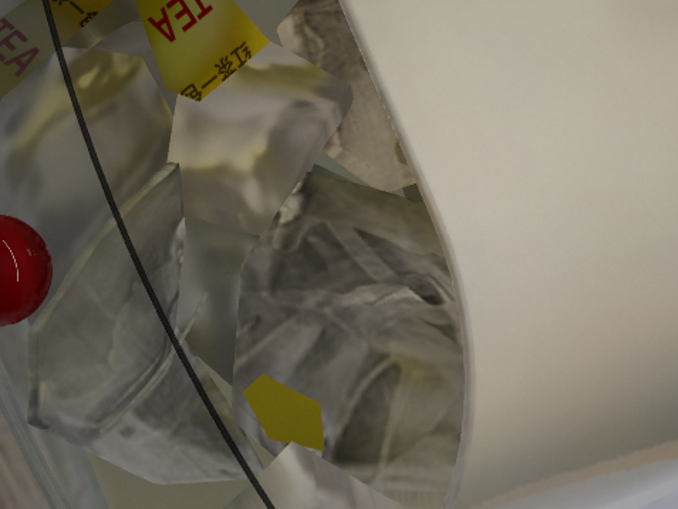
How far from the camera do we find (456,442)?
38.3 centimetres

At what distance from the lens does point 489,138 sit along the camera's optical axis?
0.32 m

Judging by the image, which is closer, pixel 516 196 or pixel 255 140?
pixel 516 196

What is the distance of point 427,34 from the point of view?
32.1cm

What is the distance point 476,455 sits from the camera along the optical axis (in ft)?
1.05

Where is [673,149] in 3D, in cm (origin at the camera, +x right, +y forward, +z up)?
(4.5, 33.4, 1.4)

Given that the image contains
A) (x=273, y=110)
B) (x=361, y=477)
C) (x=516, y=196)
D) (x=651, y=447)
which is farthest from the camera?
(x=273, y=110)

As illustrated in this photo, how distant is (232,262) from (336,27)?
47mm

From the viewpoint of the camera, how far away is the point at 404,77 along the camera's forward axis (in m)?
0.32

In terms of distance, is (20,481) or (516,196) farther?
(20,481)

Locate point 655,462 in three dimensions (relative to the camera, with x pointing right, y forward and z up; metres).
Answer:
(0.045, 0.355, -0.030)

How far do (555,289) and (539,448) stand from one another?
0.02 m

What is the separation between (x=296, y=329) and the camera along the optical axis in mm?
390

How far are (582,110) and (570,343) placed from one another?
1.22 inches

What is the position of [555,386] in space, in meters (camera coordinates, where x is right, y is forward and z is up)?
(0.028, 0.324, -0.017)

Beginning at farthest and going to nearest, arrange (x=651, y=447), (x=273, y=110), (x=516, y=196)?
1. (x=273, y=110)
2. (x=651, y=447)
3. (x=516, y=196)

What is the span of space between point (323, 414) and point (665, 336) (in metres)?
0.07

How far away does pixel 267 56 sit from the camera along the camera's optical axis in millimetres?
421

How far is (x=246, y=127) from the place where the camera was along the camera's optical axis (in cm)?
40.6

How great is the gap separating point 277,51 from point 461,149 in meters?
0.11

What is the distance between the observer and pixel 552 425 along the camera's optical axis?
0.33 m

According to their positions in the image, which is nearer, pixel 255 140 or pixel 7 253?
pixel 7 253

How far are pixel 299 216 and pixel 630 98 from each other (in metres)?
0.08
